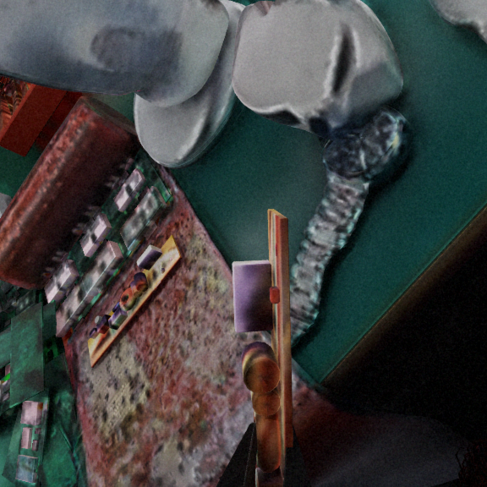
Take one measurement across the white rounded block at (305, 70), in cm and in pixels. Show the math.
Actual span ≈ 8.5 cm
Edge pixels: (231, 70), (402, 70)
Apparent span = 402 − 231 = 171 px
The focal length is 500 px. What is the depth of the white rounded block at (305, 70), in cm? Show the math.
Depth = focal length × actual span / apparent span = 500 × 8.5 / 171 = 24.9 cm
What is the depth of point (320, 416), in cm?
24.5
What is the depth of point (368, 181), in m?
0.248
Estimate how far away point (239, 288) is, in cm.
11.5
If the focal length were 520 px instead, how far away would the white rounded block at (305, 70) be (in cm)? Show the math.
Depth = focal length × actual span / apparent span = 520 × 8.5 / 171 = 25.8 cm
